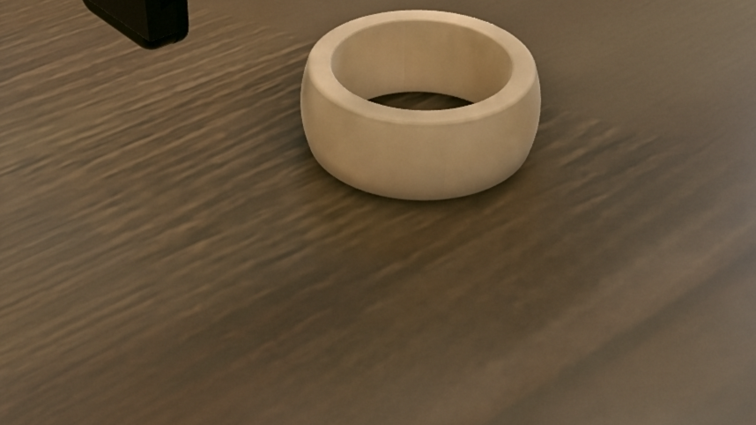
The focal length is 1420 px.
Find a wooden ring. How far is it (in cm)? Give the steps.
Position in the image: (499, 78)
Edge pixels: (300, 105), (540, 105)
Apparent size = 540 - 300 = 240 px
Physical size ≈ 4.1 cm
Distance = focal length · physical size / apparent size = 1420 · 4.1 / 240 = 24.3 cm
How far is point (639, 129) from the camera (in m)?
0.264
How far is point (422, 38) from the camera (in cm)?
26.5
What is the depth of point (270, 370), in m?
0.204
